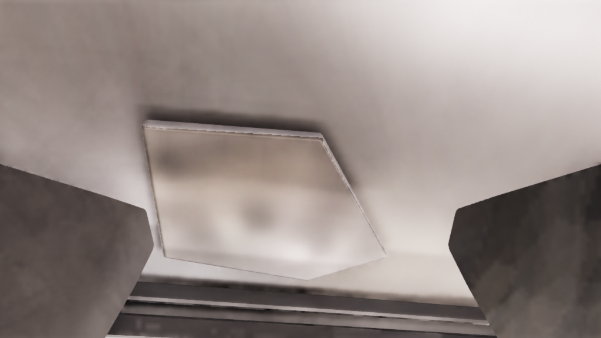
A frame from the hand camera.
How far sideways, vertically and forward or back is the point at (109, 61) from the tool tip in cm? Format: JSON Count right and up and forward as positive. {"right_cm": -4.5, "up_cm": 3.6, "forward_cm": 1.5}
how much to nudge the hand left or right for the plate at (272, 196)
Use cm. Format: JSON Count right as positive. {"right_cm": -0.8}
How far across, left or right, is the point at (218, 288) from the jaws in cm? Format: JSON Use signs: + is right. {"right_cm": -2.7}
